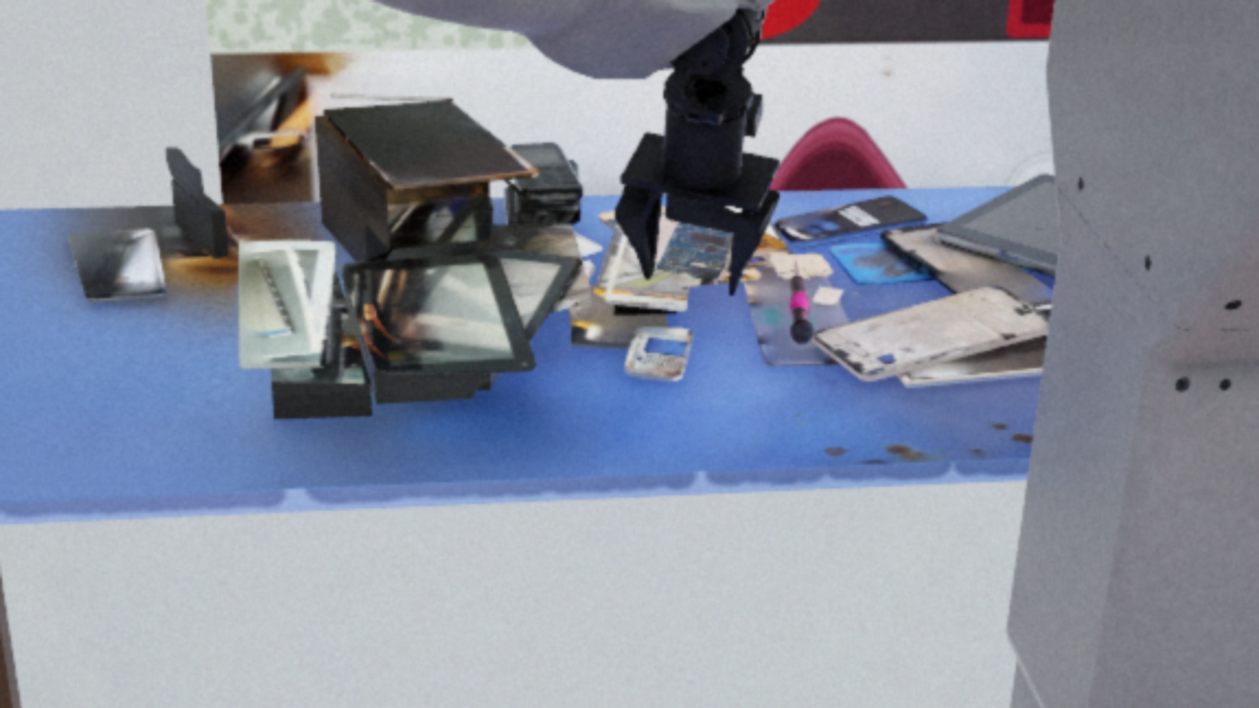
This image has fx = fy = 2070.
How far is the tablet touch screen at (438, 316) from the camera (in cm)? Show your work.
Physical size ≈ 11.6 cm
Edges: (357, 321), (518, 312)
Size in pixels = √((518 - 357)² + (321 - 312)²) = 161 px
Distance from the camera = focal length · physical size / size in pixels = 2070 · 11.6 / 161 = 149.1 cm
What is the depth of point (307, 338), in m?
1.444
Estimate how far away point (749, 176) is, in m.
1.488
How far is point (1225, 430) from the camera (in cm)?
105.3
